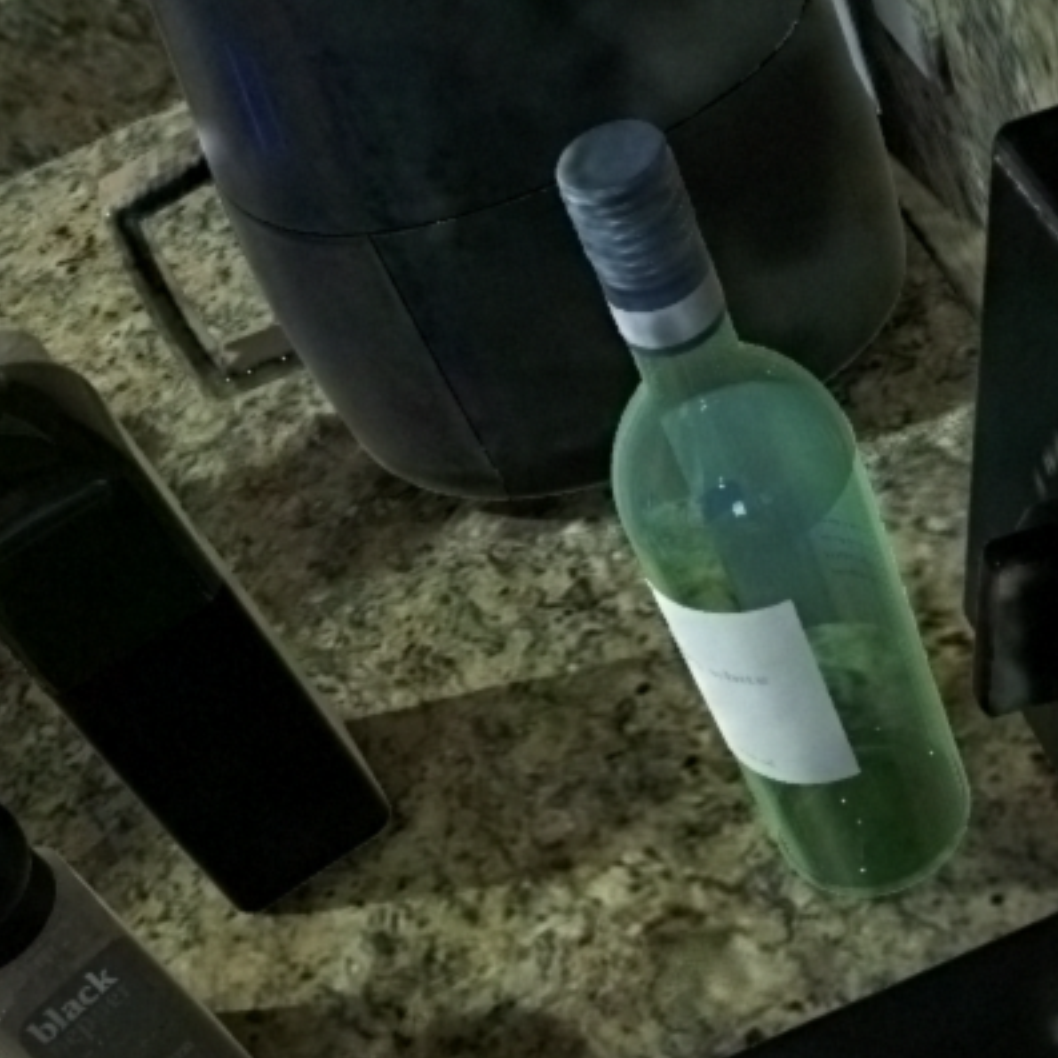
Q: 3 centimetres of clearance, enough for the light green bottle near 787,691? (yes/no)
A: no
